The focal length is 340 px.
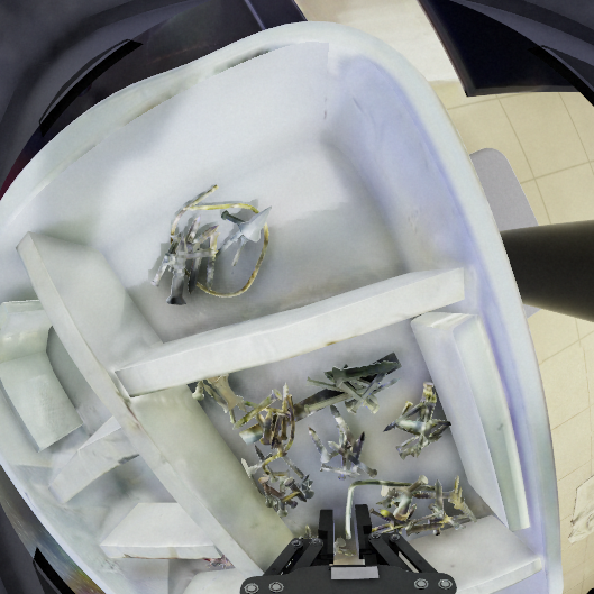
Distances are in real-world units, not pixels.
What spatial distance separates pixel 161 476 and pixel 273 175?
146mm

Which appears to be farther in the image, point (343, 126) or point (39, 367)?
point (39, 367)

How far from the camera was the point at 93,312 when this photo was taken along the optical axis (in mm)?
139

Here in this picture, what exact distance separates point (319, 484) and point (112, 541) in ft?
0.45

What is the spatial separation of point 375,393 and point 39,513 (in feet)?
0.68

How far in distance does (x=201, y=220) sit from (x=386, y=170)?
0.09 metres

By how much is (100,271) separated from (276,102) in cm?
11.8

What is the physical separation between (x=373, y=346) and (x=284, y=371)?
4.6 centimetres

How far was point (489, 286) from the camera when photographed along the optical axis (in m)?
0.10

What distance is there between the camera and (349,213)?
0.15m

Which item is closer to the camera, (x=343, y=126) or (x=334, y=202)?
(x=343, y=126)

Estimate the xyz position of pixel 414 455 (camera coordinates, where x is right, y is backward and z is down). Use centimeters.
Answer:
(6.2, -16.0, 8.4)

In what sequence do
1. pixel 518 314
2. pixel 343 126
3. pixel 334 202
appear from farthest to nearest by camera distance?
pixel 334 202 > pixel 343 126 > pixel 518 314

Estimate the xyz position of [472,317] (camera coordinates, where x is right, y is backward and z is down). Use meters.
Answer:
(0.061, -0.108, 0.006)

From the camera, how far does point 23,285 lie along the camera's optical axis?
151 mm

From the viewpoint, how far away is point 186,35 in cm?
16.5

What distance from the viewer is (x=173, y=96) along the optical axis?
101 millimetres

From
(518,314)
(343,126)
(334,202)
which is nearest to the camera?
(518,314)

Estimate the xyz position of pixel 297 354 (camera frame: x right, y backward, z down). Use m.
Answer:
(0.000, -0.113, 0.019)

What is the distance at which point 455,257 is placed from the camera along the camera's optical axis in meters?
0.11

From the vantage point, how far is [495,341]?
10.4 centimetres

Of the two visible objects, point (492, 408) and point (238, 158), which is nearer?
point (492, 408)

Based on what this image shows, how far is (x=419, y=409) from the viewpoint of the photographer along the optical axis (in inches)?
6.12
